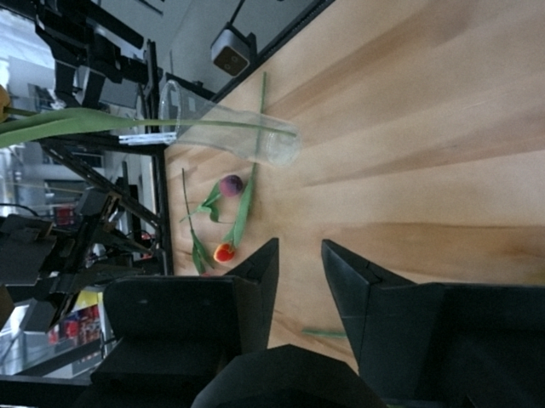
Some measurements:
distance camera to the clear vase at (x=209, y=121) = 5.5 in
farther target (the yellow red tulip flower at (x=225, y=253), the point at (x=466, y=98)) = The yellow red tulip flower at (x=225, y=253)
shallower of the point at (x=394, y=8) and the purple tulip flower at (x=227, y=189) = The point at (x=394, y=8)
the point at (x=328, y=246) distance to camera = 3.6 in
